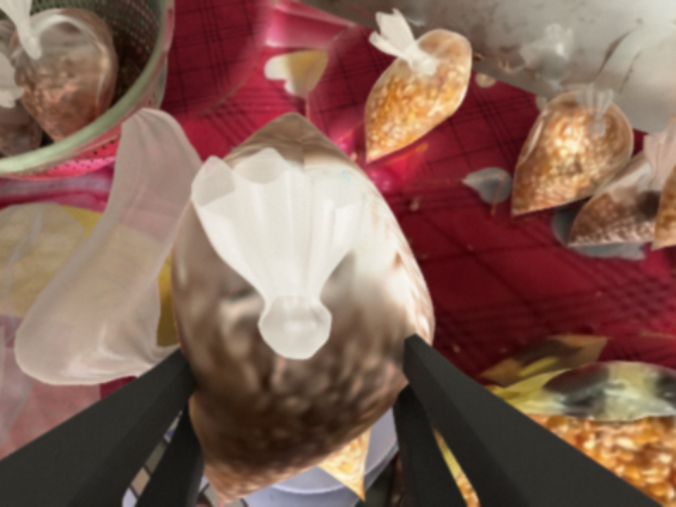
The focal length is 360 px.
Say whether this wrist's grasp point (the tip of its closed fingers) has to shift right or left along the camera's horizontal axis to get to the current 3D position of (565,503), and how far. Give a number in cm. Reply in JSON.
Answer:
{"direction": "right", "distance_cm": 3.9}

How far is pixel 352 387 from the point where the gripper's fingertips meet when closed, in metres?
0.03

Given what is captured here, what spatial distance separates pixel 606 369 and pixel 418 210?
7.05 inches

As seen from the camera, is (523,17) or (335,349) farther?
(523,17)

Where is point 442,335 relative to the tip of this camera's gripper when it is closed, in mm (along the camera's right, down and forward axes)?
(95, 41, 183)

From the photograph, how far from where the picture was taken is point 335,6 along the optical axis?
62.7 cm

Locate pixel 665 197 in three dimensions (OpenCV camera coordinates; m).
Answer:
(0.214, -0.037, 0.254)

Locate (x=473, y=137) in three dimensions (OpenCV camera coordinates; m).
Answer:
(0.133, -0.115, 0.366)

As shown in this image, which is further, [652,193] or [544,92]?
[544,92]

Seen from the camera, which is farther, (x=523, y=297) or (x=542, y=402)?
(x=523, y=297)

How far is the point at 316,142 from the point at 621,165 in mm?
307

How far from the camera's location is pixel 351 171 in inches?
4.18

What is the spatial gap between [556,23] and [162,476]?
58.5cm

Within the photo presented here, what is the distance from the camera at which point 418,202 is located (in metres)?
0.34

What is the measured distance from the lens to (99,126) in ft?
0.76

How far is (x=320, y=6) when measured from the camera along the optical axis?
646mm

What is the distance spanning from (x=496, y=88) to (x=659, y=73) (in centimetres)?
20.6

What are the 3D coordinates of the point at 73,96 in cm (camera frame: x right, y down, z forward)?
(-20.6, -12.2, 26.3)

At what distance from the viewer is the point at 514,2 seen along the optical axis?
46.5cm

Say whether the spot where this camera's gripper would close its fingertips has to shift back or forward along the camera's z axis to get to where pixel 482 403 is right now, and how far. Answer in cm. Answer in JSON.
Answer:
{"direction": "back", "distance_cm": 4.7}

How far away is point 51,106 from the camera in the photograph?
0.26 metres

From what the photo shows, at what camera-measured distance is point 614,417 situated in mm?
220

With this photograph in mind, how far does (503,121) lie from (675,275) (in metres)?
0.19

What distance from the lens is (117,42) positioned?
357mm

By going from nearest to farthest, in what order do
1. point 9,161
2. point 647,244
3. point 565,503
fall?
point 565,503
point 9,161
point 647,244

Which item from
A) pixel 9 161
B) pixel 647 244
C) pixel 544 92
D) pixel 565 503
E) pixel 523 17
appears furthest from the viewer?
pixel 544 92

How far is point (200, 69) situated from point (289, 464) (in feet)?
1.32
